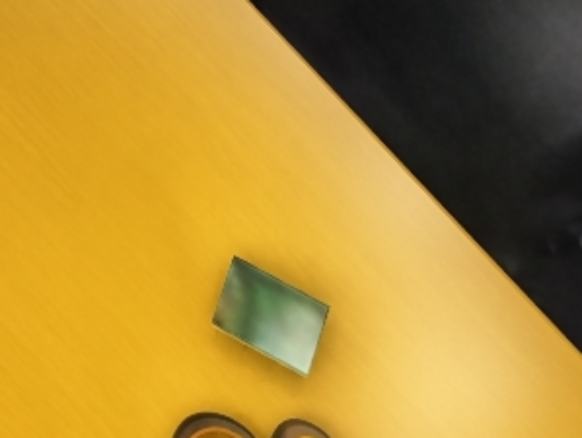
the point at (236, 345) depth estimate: 453 millimetres.
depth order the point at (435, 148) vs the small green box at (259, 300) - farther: The point at (435, 148).
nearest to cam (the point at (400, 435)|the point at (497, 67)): The point at (400, 435).
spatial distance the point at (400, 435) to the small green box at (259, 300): 94 millimetres.
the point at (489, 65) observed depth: 1554 millimetres.
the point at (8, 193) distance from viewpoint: 467 millimetres.
